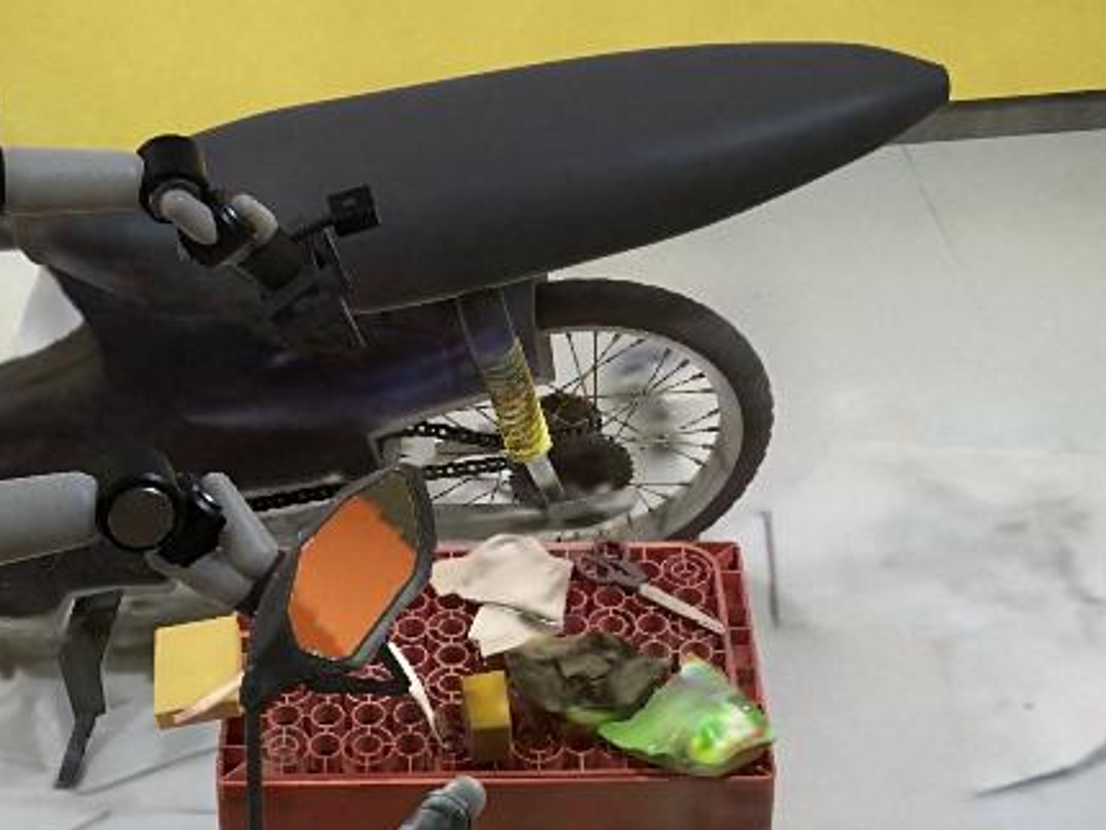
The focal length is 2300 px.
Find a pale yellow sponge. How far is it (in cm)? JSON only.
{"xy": [201, 653], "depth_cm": 201.2}
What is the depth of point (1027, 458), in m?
3.221
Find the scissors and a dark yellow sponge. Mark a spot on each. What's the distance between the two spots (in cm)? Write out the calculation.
Scissors: at (641, 587), depth ≈ 207.8 cm
Dark yellow sponge: at (489, 713), depth ≈ 190.1 cm
Gap across the image ≈ 16.7 cm
Depth gap = 207.8 - 190.1 = 17.7 cm
Straight-line distance = sqrt(gap across the image^2 + depth gap^2) = sqrt(16.7^2 + 17.7^2) = 24.3 cm
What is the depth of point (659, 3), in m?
3.712
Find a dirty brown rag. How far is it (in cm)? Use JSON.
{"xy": [549, 677], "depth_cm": 192.4}
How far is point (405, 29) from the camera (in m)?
3.700
